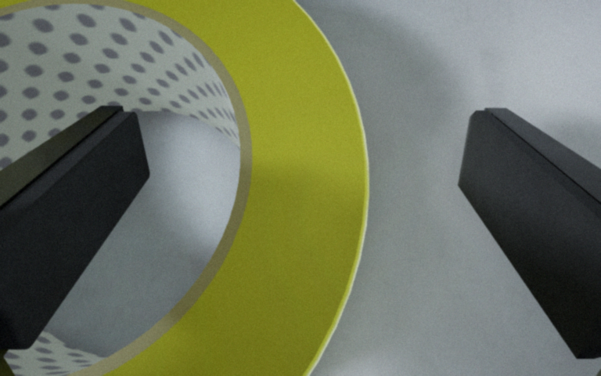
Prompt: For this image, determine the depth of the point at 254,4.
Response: 8.5 centimetres.

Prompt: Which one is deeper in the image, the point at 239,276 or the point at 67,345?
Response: The point at 67,345.

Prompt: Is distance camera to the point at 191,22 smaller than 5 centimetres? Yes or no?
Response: No.

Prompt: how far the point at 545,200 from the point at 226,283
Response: 5.0 centimetres.

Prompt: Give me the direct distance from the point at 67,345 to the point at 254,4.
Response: 10.2 centimetres.

